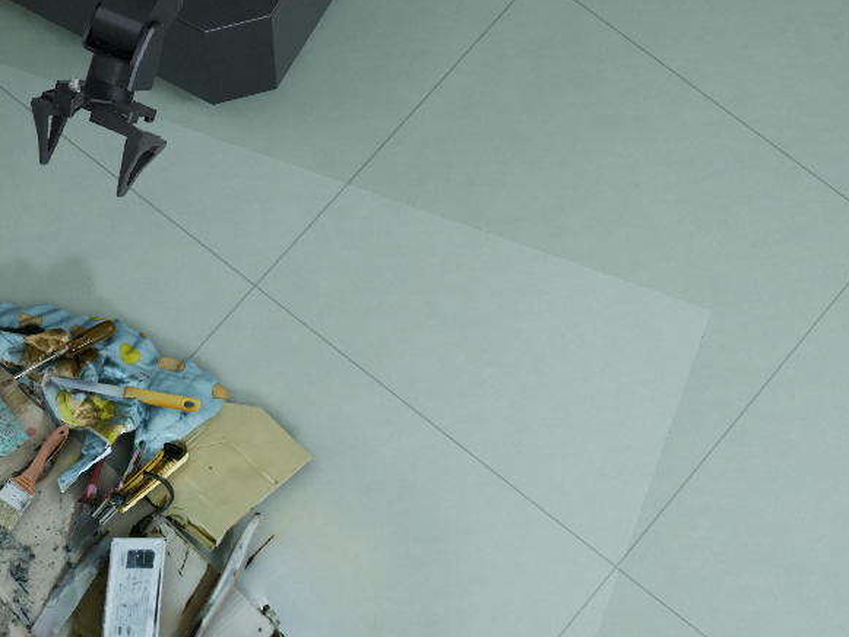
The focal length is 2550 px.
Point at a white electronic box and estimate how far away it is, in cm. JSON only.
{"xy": [139, 571], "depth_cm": 316.6}
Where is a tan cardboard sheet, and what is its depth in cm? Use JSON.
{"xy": [249, 449], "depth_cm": 325.4}
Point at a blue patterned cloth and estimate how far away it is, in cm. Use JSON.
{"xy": [124, 351], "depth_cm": 328.0}
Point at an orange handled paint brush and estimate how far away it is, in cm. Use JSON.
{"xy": [15, 501], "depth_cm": 322.5}
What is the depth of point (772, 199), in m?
3.42
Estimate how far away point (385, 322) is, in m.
3.34
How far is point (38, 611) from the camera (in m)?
3.19
